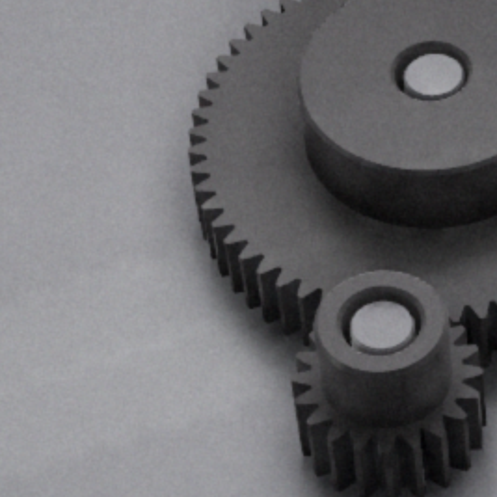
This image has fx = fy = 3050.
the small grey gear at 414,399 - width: 2 centimetres
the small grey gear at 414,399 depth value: 35 centimetres
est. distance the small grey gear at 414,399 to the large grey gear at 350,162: 3 centimetres
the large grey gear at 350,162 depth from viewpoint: 37 centimetres
